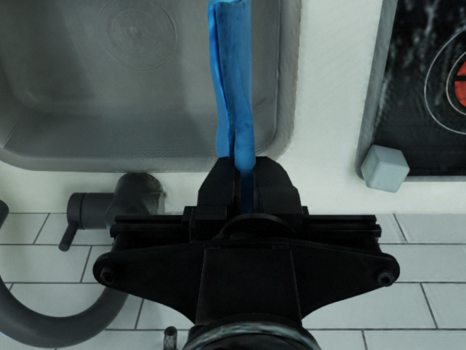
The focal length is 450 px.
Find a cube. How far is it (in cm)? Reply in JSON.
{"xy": [386, 168], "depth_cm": 32.2}
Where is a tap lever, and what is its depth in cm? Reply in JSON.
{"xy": [73, 212], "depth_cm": 33.8}
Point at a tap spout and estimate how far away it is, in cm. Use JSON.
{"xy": [15, 328], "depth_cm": 23.5}
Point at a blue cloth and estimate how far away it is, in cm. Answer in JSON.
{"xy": [236, 23], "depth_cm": 19.1}
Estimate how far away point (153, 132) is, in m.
0.378
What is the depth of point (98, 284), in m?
0.330
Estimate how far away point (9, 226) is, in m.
0.378
